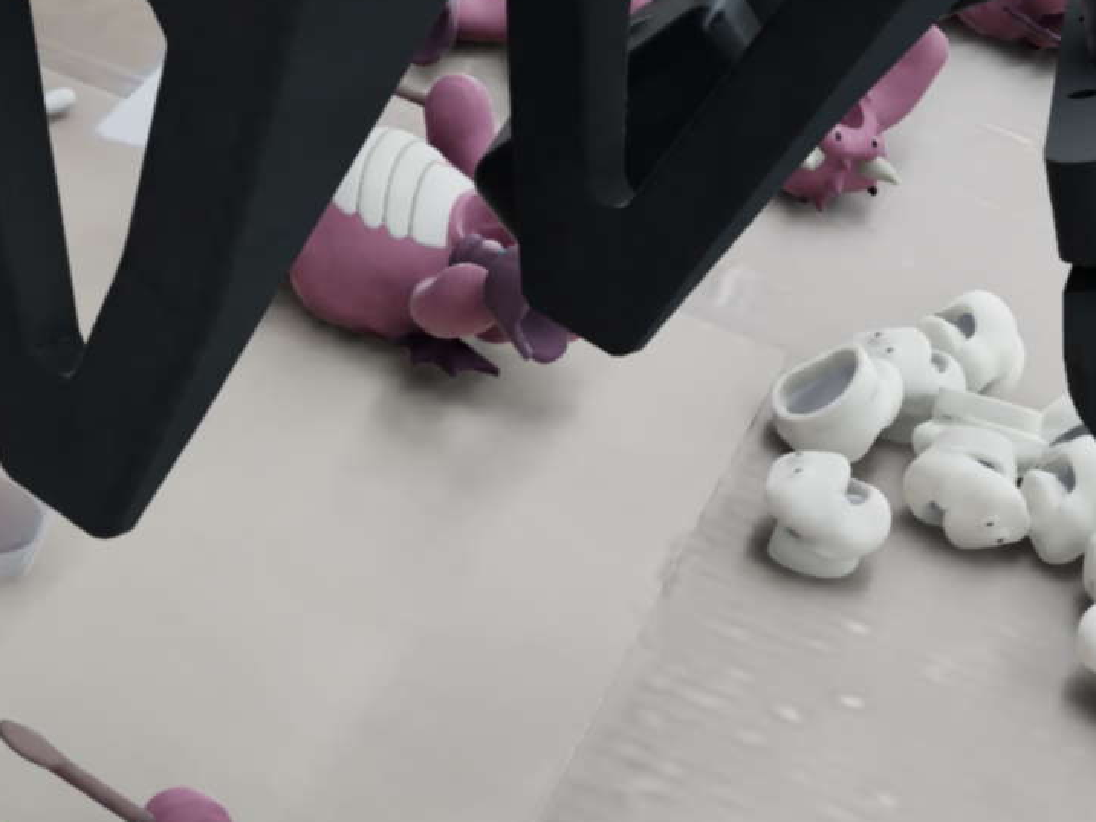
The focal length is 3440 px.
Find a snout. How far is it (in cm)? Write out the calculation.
Pixel: (974, 475)
Opposite edges: (948, 428), (977, 548)
Apparent size = √((977 − 948)² + (548 − 428)²) = 123 px
Real size ≈ 2.4 cm
Distance = focal length × real size ÷ apparent size = 3440 × 2.4 ÷ 123 = 67.1 cm
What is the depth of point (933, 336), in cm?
71.5
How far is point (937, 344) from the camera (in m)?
0.71
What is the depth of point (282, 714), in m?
0.55
